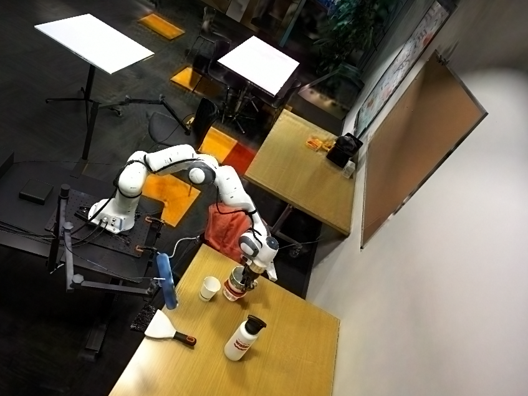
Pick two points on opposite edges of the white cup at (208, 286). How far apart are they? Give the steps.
Physical size ≈ 12.3 cm
Edges: (199, 296), (216, 279)
Size in the image = √((216 - 199)² + (296 - 279)²) = 24 px
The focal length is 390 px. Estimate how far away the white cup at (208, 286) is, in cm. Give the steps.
Depth = focal length · physical size / size in the image = 390 · 12.3 / 24 = 199.9 cm
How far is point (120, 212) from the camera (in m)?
1.89
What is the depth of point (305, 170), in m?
3.40
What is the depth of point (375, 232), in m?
2.47
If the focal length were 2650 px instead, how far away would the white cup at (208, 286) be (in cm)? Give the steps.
Depth = focal length · physical size / size in the image = 2650 · 12.3 / 24 = 1358.1 cm
